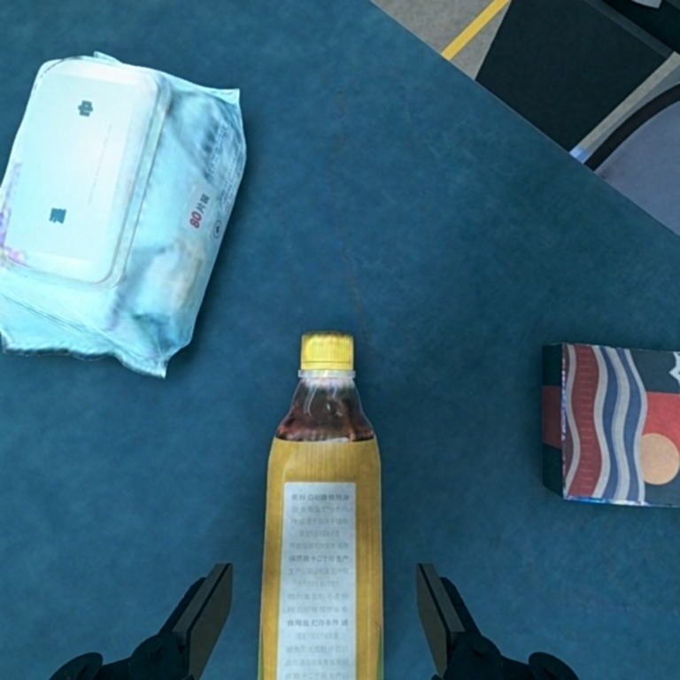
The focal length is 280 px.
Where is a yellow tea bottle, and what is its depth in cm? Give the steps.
Pixel: (306, 514)
Edges: (265, 525), (381, 525)
Size in the image = 381 - 265 = 116 px
True size ≈ 5.5 cm
Distance = focal length × true size / size in the image = 280 × 5.5 / 116 = 13.3 cm
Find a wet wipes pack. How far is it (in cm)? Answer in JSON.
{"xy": [76, 215], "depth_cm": 13.9}
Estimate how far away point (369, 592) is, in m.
0.126
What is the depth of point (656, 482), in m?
0.168
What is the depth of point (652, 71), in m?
0.236
